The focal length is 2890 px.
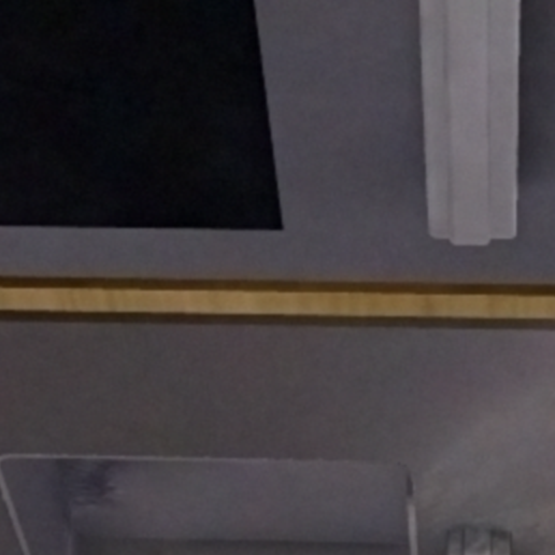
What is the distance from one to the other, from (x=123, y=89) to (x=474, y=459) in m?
0.204

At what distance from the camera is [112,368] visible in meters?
0.768

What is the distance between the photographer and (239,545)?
97.3 cm

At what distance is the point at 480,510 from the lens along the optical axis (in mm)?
835

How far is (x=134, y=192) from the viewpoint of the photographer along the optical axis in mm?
686

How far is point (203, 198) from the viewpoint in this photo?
68.7 centimetres

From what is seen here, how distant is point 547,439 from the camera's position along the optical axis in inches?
31.17

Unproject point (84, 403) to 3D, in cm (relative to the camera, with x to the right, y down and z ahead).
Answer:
(-5.2, 3.4, 78.7)

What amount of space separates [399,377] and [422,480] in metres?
0.064

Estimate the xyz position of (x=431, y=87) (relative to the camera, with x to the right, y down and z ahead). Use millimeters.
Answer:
(31, -38, 577)

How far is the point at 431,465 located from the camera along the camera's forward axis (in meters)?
0.810

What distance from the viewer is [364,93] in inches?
25.31

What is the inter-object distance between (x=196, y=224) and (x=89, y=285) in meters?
0.046

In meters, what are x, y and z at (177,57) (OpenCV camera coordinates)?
(-0.022, -0.048, 0.634)

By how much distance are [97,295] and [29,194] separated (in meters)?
0.051

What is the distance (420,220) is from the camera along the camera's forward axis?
69.1 cm
